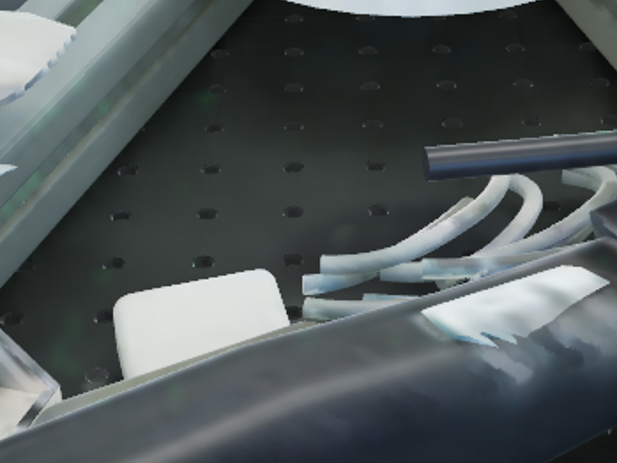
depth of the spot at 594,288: 16 inches.
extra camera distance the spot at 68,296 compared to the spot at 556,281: 3 inches.
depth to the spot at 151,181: 21 inches.
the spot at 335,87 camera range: 23 inches.
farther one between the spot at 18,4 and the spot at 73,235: The spot at 18,4.
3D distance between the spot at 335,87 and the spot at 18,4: 5 inches.
